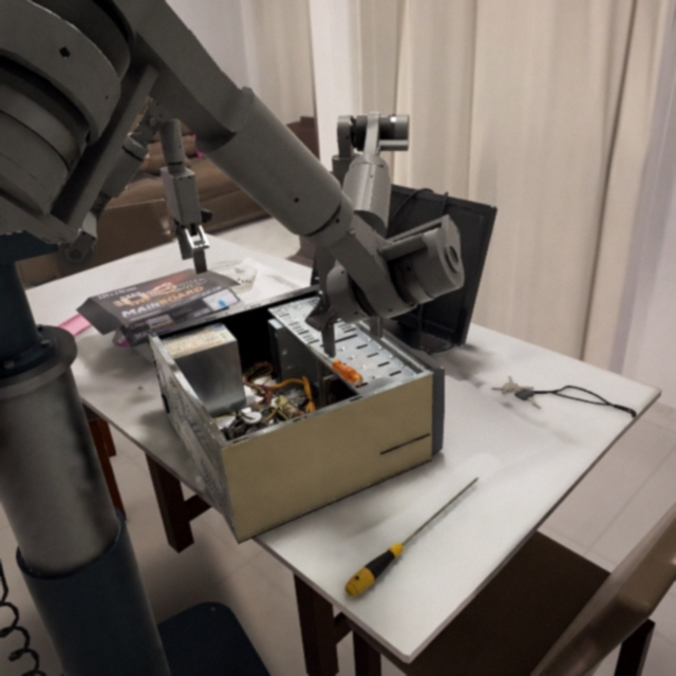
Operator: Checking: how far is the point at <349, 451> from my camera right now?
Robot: Around 40.5in.
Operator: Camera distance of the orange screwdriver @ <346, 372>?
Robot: Around 41.9in.
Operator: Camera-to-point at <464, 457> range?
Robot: Around 44.8in.
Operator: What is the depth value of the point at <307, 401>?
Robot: Around 47.3in.
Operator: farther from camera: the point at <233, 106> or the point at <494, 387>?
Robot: The point at <494, 387>.
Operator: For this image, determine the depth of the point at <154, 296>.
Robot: Around 61.0in.
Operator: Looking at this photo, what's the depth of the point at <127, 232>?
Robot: Around 85.5in.
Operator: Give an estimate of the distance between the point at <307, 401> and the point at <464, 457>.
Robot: Around 11.8in.
